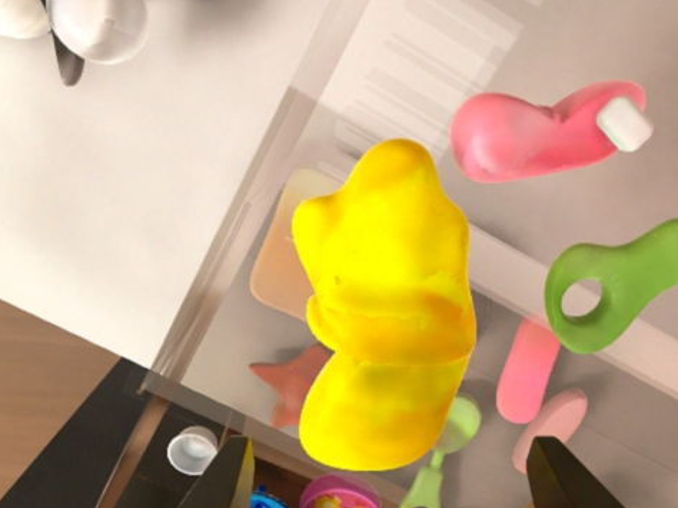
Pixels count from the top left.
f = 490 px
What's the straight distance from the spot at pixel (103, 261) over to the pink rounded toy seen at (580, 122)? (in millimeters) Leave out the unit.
240

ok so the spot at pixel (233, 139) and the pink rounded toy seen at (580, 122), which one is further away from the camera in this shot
spot at pixel (233, 139)

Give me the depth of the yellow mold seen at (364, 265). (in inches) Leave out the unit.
4.4

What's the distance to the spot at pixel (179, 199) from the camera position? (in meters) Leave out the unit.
0.249

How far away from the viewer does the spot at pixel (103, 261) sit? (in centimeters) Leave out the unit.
26.1

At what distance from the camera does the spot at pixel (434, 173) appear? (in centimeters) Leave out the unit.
11.0

